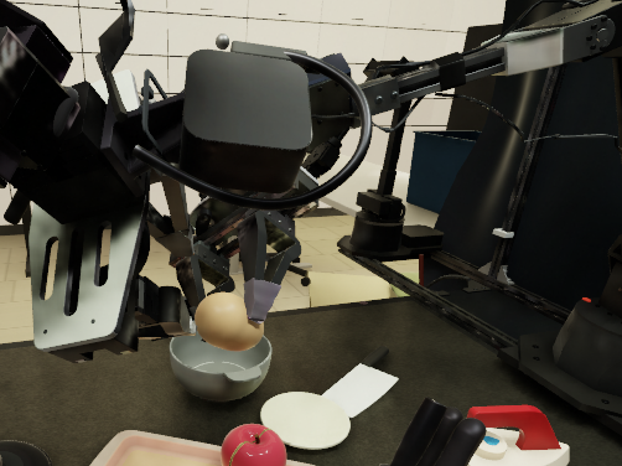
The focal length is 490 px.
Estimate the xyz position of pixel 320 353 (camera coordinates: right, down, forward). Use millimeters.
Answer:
(7, 177, 698)

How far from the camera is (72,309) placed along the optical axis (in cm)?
21.2

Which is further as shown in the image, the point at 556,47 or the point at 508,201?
the point at 508,201

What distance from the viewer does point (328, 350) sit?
711mm

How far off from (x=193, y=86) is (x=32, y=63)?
0.180 ft

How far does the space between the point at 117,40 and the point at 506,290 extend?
0.93 meters

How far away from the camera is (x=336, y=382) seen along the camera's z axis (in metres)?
0.63

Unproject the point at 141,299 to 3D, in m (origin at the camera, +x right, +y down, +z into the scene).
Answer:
(-0.081, 0.032, 0.218)

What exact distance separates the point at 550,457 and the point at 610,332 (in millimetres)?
186

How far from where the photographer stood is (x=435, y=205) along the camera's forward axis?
5.736ft

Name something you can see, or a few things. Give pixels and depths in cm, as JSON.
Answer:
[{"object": "toy sharpening steel", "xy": [433, 409], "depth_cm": 30.4}, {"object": "cream plate", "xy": [300, 409], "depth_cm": 55.8}, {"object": "brown egg", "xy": [224, 326], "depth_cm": 33.7}]

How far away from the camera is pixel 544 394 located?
66.5 cm

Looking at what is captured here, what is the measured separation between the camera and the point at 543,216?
0.95 meters

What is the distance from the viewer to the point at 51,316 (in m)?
0.19

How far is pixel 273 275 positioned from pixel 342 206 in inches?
56.09

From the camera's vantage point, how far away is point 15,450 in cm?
41.2

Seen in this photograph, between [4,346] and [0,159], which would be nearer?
[0,159]

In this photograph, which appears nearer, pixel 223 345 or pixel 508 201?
pixel 223 345
